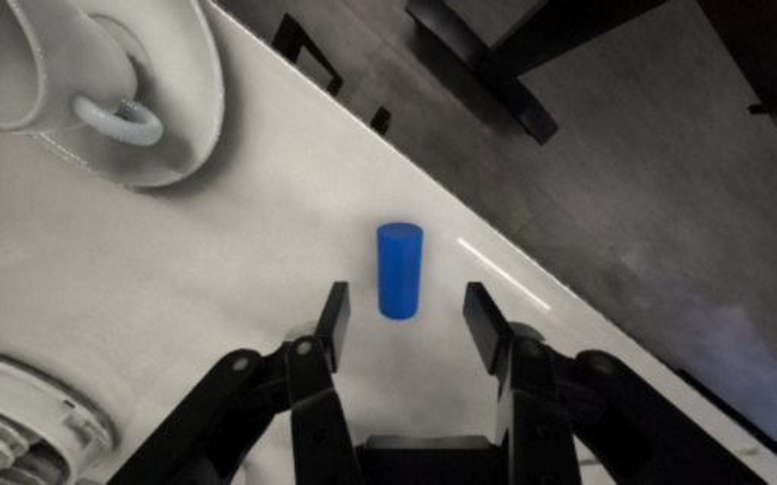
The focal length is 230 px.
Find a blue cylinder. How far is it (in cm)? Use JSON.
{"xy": [396, 278], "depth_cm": 14.2}
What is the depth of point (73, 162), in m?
0.127
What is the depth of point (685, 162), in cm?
93.4
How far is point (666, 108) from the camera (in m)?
0.857
